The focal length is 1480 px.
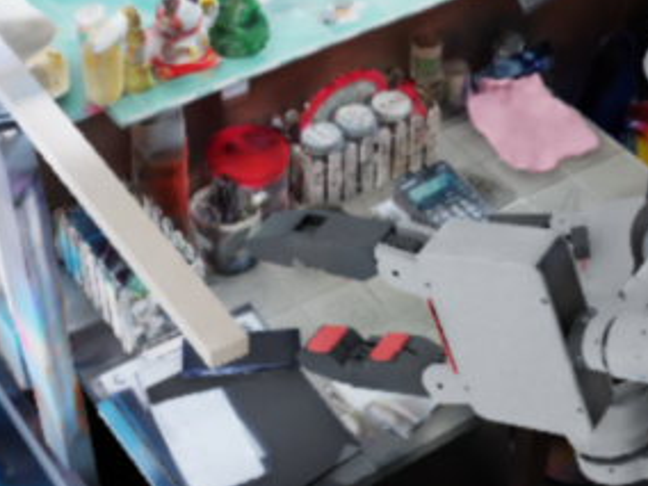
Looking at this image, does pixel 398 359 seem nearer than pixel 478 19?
Yes

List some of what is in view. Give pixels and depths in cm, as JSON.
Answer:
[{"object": "white paper", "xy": [208, 436], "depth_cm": 186.6}, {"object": "white picket container", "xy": [313, 181], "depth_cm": 212.8}, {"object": "black clipboard", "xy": [300, 441], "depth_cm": 186.3}, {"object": "pink cloth", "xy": [525, 140], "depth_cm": 228.2}]

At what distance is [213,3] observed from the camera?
6.526 feet

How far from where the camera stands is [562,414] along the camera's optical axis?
1159 millimetres

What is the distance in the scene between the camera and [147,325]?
1972 mm

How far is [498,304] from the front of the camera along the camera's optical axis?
1.12 metres

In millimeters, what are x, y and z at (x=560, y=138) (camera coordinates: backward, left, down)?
(-2285, -366, -162)

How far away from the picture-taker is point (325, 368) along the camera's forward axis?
1.32 meters

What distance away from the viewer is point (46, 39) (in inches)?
74.57

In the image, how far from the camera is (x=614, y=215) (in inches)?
78.38

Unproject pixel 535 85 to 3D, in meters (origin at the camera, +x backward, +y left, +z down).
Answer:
(-2.359, -0.337, -0.252)

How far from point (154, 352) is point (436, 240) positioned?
0.90 m

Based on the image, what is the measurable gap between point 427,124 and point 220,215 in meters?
0.36

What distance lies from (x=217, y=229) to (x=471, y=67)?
2.011 ft

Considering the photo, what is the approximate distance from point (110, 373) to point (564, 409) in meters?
0.93

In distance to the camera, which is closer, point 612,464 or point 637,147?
point 612,464

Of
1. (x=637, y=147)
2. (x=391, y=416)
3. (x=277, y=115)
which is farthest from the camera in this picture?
(x=637, y=147)

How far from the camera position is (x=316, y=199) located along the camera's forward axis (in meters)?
2.16
